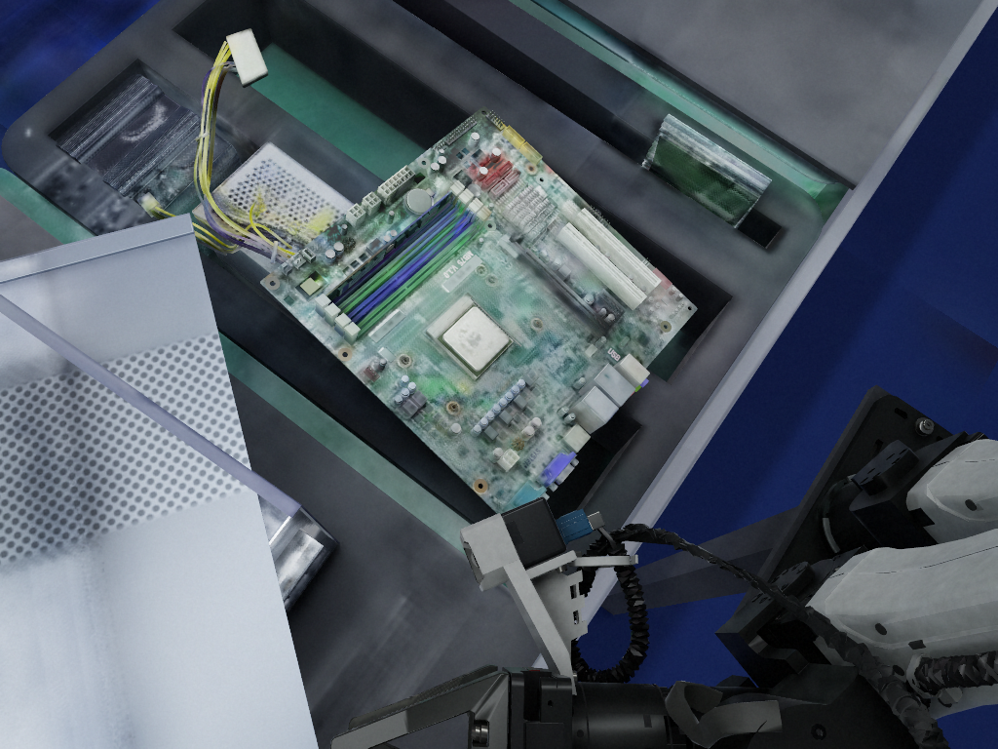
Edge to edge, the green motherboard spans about twenty-four centimetres.
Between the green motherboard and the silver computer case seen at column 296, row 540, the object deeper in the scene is the green motherboard.
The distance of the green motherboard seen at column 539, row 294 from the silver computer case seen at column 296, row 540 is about twenty-eight centimetres.
